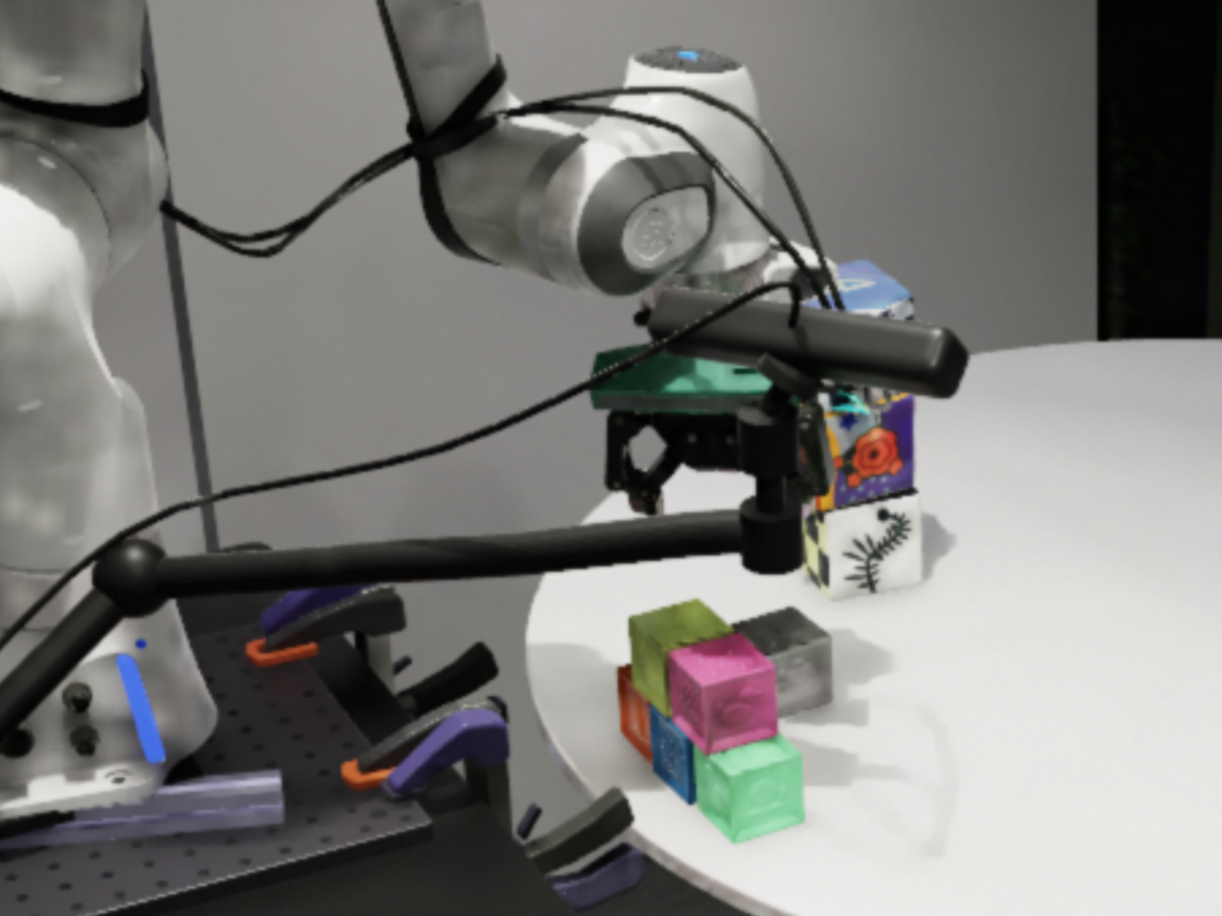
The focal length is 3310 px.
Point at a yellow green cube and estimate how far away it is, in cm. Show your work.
Pixel: (654, 624)
Endpoints: (634, 688), (700, 599)
Size in the image = √((700 - 634)² + (688 - 599)²) = 111 px
Real size ≈ 7.5 cm
Distance from the camera = focal length × real size / size in the image = 3310 × 7.5 / 111 = 223.6 cm
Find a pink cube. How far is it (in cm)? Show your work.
Pixel: (730, 673)
Endpoints: (709, 642), (737, 747)
Size in the image = √((737 - 709)² + (747 - 642)²) = 109 px
Real size ≈ 7.4 cm
Distance from the camera = focal length × real size / size in the image = 3310 × 7.4 / 109 = 224.7 cm
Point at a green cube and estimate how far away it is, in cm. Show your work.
Pixel: (776, 795)
Endpoints: (743, 745), (758, 837)
Size in the image = √((758 - 743)² + (837 - 745)²) = 93 px
Real size ≈ 6.1 cm
Distance from the camera = focal length × real size / size in the image = 3310 × 6.1 / 93 = 217.1 cm
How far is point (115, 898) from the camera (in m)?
1.934
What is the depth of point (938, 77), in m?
3.274
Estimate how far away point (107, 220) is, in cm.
189.0
